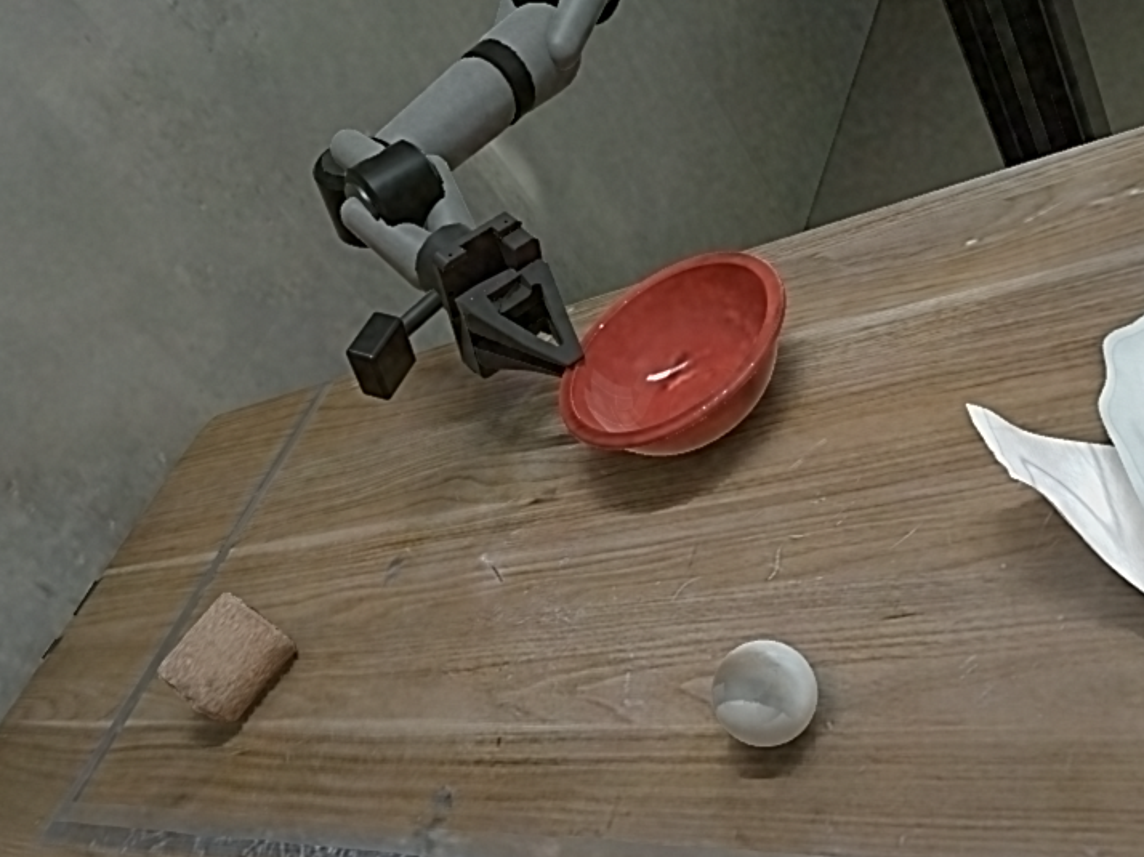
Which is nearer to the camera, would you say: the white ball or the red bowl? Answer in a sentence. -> Weighing the white ball against the red bowl for camera distance, the nearer is the white ball.
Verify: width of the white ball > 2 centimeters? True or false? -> True
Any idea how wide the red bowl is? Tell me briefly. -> The red bowl is approximately 15.3 centimeters in width.
